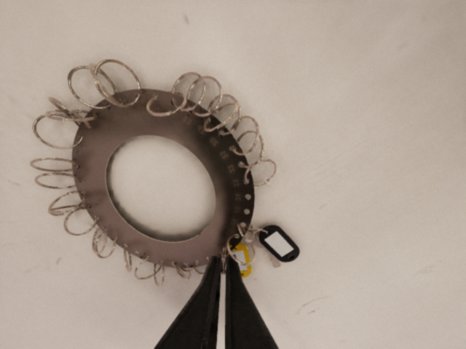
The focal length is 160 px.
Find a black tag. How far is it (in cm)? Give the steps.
Location: (282, 248)
Edge pixels: (270, 252), (287, 235)
Span in the image = √((287 − 270)² + (252 − 235)²) = 24 px
Real span ≈ 2.2 cm
Distance = focal length × real span / span in the image = 160 × 2.2 / 24 = 14.7 cm
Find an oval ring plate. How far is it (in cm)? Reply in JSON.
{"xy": [226, 213], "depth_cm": 11.5}
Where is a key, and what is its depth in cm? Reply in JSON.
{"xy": [277, 262], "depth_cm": 15.3}
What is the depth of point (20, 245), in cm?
15.7
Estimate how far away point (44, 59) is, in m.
0.10
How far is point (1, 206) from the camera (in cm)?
14.0
